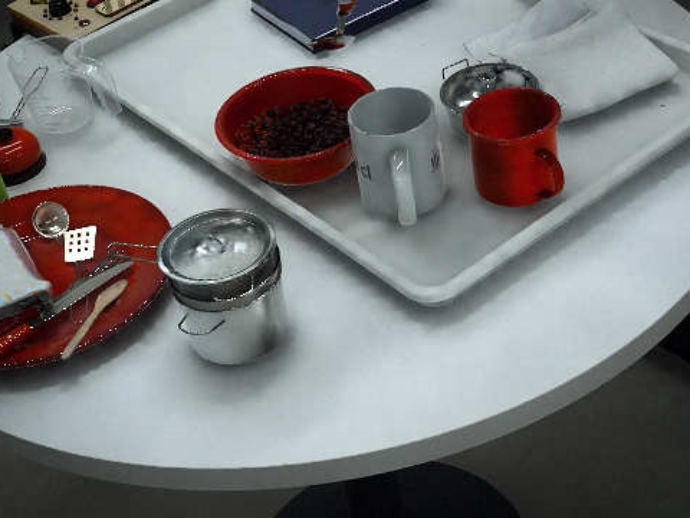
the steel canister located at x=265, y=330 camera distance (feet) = 3.8
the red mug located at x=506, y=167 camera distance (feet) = 4.0
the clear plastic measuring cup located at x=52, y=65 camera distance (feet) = 4.9
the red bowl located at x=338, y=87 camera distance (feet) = 4.6
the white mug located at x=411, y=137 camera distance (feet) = 4.0
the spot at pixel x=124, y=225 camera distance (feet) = 4.3
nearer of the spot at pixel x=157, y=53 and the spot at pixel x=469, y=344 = spot at pixel x=469, y=344
